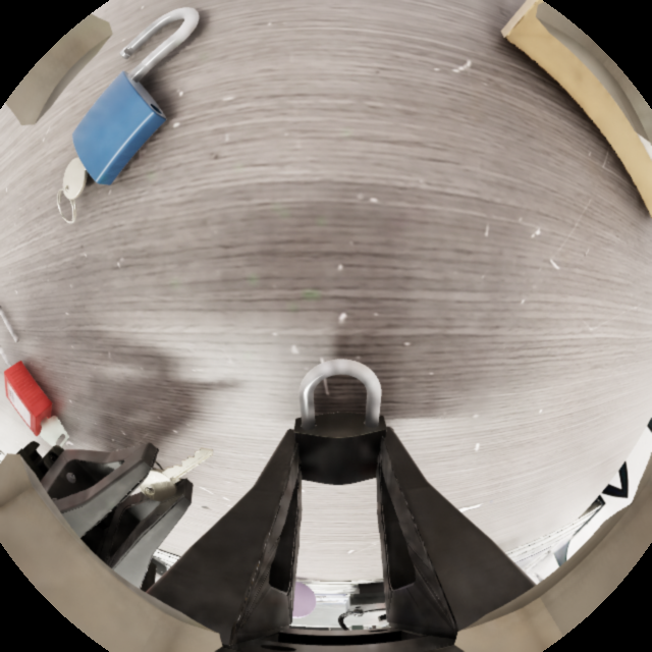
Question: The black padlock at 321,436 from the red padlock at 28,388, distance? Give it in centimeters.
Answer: A string stretched from the black padlock at 321,436 to the red padlock at 28,388 would measure 21.5 centimetres.

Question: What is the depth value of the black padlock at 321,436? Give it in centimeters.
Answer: From the lens, the black padlock at 321,436 is about 8.3 centimetres away.

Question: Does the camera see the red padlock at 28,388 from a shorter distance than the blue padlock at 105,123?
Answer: no

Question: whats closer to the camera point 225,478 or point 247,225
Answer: Looking at point 225,478 and point 247,225, the camera sits closer to point 247,225.

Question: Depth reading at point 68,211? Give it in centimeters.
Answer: The camera is separated from point 68,211 by 7.7 centimetres.

